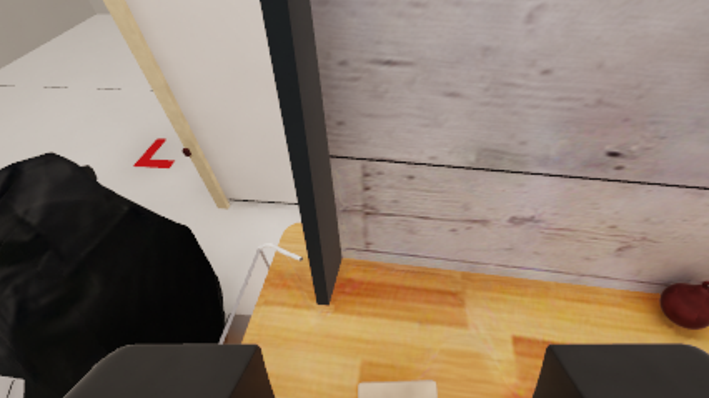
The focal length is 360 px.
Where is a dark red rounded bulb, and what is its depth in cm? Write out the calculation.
Position in the image: (679, 305)
Opposite edges: (689, 283), (689, 329)
Size in pixels = 329 − 283 = 46 px
True size ≈ 3.2 cm
Depth = focal length × true size ÷ size in pixels = 360 × 3.2 ÷ 46 = 25.0 cm
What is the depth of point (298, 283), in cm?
30.3
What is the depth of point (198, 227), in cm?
128.7
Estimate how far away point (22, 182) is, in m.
0.870
